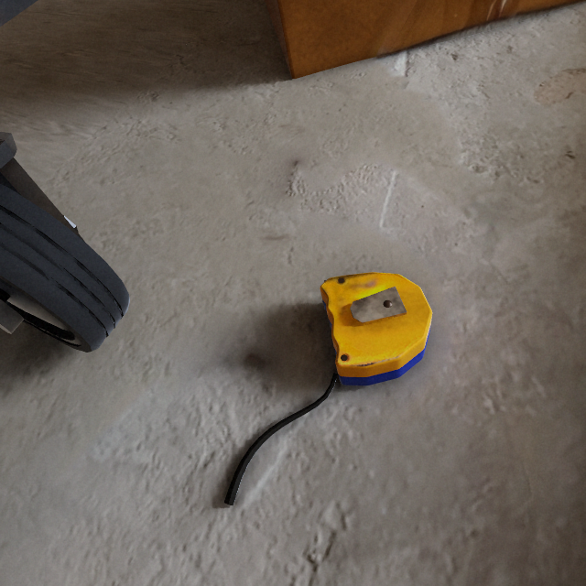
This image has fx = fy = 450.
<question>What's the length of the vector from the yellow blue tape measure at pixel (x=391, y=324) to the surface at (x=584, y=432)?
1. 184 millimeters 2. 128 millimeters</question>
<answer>2</answer>
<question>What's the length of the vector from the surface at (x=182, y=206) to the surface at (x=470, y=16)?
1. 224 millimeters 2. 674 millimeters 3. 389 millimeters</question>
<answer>3</answer>
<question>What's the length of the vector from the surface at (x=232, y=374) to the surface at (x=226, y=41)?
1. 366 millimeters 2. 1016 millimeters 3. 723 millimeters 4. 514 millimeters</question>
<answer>4</answer>
